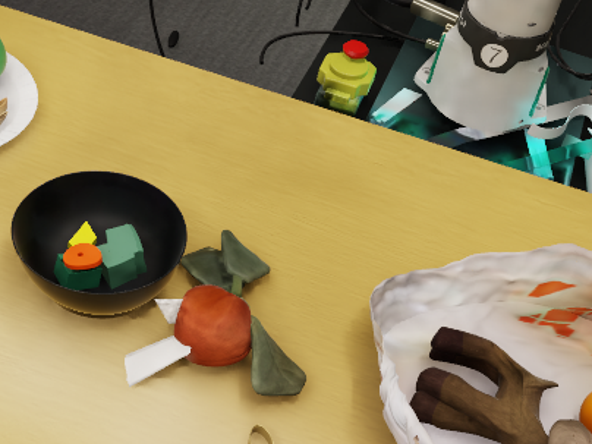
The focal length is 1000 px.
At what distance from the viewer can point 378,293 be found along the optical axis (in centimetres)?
99.8

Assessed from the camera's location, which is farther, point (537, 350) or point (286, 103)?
point (286, 103)

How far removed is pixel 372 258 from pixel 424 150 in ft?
0.702

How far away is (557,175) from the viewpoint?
1.346 meters

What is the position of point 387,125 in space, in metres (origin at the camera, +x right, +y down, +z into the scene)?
(0.123, -0.130, 1.363)

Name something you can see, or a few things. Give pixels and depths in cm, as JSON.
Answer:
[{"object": "black bowl", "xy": [63, 194], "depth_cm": 103.3}, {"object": "plush vegetable", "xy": [222, 339], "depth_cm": 92.4}]

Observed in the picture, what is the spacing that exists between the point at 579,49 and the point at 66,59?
2.674 ft

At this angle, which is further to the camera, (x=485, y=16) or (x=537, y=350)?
(x=485, y=16)

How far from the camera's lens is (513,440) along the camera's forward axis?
911mm

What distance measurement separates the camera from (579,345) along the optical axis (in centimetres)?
106.4

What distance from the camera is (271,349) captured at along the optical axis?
3.107ft

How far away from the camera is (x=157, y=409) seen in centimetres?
91.9

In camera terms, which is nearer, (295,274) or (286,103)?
(295,274)

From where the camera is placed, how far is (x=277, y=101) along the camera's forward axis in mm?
1282

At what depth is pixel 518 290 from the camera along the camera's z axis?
108.3 cm

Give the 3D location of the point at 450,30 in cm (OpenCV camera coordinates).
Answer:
(20.5, -25.5, 135.8)

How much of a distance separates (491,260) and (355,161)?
231mm

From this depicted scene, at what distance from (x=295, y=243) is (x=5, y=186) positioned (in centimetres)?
32.4
